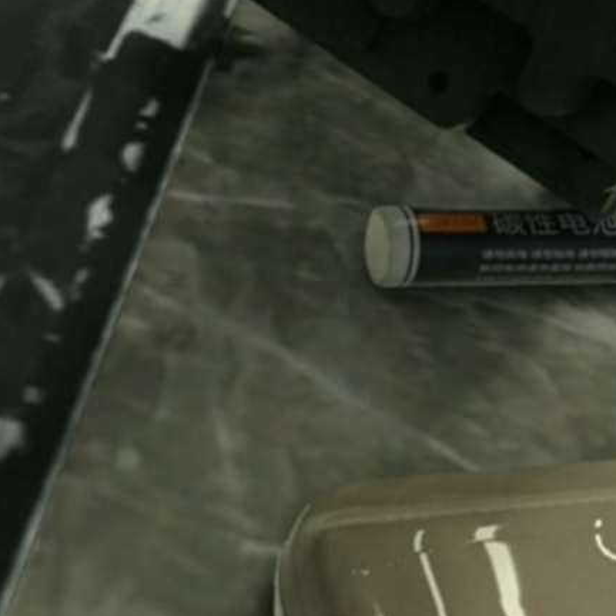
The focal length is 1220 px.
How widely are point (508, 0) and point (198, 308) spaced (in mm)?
53

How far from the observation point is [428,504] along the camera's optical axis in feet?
0.377

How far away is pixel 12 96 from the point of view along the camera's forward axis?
6.73 inches

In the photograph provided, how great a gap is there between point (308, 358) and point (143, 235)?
0.027 metres

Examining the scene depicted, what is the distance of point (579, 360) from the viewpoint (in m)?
0.157

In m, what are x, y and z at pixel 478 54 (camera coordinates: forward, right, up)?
(0.132, 0.018, 0.027)

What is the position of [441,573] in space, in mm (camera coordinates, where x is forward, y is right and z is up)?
(101, 11, -22)

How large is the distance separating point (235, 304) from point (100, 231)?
1.9 centimetres

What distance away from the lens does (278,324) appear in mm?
151

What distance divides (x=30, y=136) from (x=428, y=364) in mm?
61

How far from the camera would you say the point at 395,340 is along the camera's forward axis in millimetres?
153

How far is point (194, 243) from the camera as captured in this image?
15.9 cm

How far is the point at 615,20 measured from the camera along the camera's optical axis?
118mm

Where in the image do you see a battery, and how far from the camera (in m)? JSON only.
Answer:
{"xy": [435, 245], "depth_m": 0.154}

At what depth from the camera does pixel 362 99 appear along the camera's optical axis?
0.626 ft
